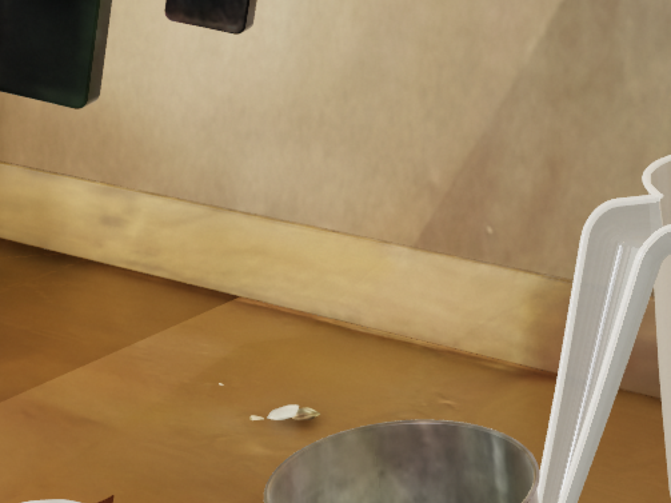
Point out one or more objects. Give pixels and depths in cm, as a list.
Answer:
- metal measuring cups (367, 470): 57.3 cm

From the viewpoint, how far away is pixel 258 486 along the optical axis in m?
0.629

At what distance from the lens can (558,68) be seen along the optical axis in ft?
2.334

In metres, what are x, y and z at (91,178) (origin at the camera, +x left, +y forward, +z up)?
(0.124, 0.866, 0.037)

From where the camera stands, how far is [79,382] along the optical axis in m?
0.721

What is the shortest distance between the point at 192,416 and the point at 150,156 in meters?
0.193

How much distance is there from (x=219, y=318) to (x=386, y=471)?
0.787 ft

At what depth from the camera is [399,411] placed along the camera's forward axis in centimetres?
69.8

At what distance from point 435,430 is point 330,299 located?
23.2cm

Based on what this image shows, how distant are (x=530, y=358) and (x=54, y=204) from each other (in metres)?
0.275

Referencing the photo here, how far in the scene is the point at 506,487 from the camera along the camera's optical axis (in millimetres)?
558

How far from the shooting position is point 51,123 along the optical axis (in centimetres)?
87.5

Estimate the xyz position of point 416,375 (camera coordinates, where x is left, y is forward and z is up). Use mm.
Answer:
(-34, 736, -52)

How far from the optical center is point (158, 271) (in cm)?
84.9

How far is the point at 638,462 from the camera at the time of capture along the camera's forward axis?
657mm
